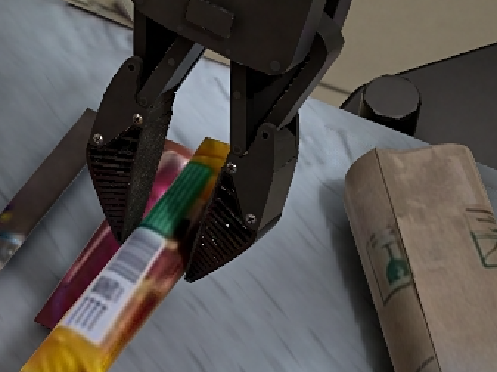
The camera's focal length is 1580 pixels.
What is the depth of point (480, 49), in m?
1.509
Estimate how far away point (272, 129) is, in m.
0.677
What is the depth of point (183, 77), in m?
0.717
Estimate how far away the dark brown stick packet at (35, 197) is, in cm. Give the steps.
Real span ~ 2.1 cm
Edges: (22, 186), (50, 209)
Span in the image = sqrt((50 - 22)**2 + (209 - 186)**2) = 36 px
Distance = focal length * real span / span in the image = 1580 * 2.1 / 36 = 92.2 cm
